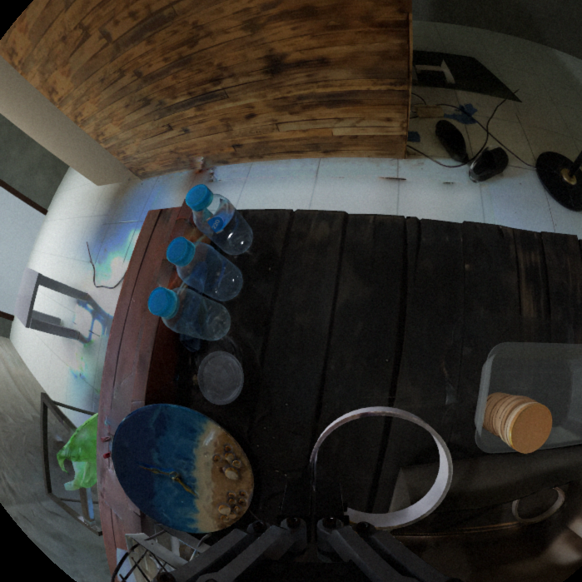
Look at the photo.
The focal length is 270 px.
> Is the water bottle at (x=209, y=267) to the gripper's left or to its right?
left
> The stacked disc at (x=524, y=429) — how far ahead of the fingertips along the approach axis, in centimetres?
roughly 2.1cm
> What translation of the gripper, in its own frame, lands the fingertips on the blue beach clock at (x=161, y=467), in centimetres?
left: 20.0cm, down: 12.0cm, forward: 12.0cm
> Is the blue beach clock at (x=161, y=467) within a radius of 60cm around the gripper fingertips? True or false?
true
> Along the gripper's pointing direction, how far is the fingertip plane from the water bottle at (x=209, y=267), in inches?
roughly 5.2in
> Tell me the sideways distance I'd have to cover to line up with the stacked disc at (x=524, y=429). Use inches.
right: 7.1in
